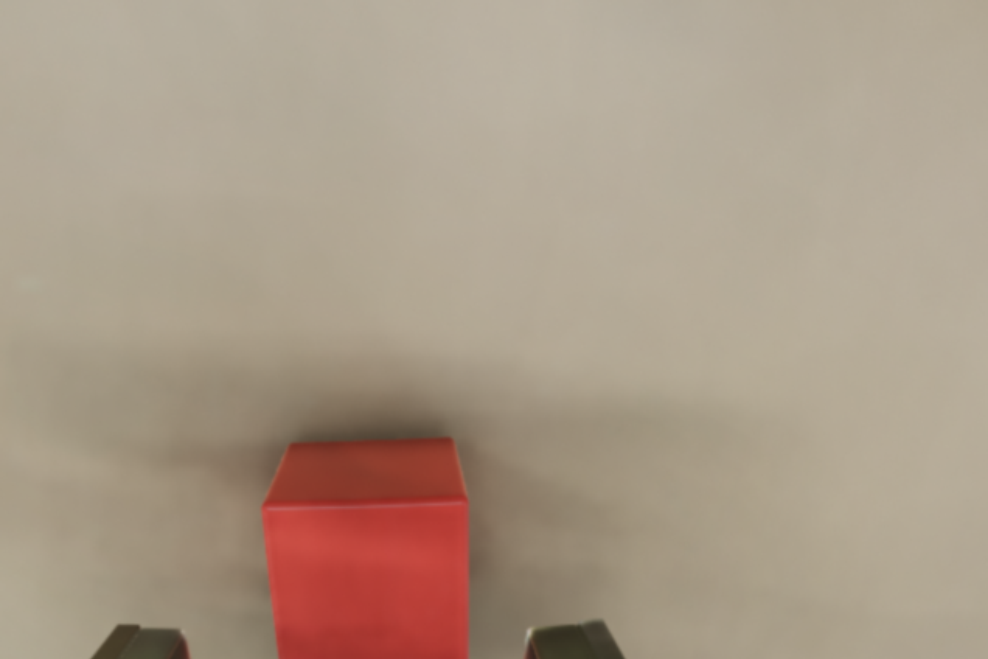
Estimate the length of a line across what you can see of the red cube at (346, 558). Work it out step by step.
True size ~ 4.8 cm
Edge pixels: (267, 561), (468, 554)
Size in pixels = sqrt((468 - 267)**2 + (561 - 554)**2) = 201 px
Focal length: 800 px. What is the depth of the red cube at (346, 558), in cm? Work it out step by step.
Depth = focal length * true size / size in pixels = 800 * 4.8 / 201 = 19.1 cm
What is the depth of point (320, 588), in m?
0.186
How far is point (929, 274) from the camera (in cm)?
22.4
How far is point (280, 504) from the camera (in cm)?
18.3
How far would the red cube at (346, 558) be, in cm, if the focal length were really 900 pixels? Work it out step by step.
Depth = focal length * true size / size in pixels = 900 * 4.8 / 201 = 21.5 cm
